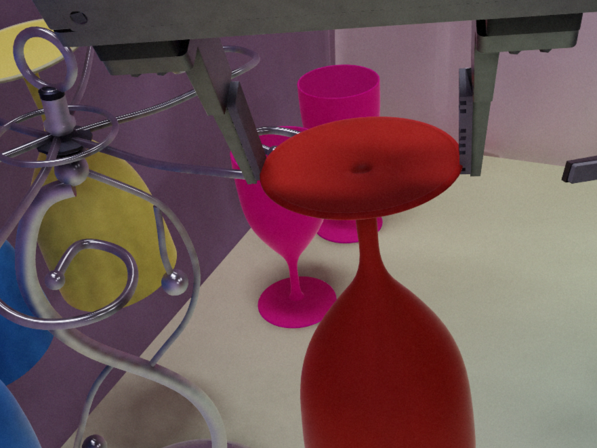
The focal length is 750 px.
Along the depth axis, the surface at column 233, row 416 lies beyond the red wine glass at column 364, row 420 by 12 in.
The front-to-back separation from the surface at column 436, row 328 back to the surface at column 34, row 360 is 5 in.
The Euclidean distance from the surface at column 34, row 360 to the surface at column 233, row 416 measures 8 in.
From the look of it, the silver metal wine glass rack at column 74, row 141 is 14 in from the camera.
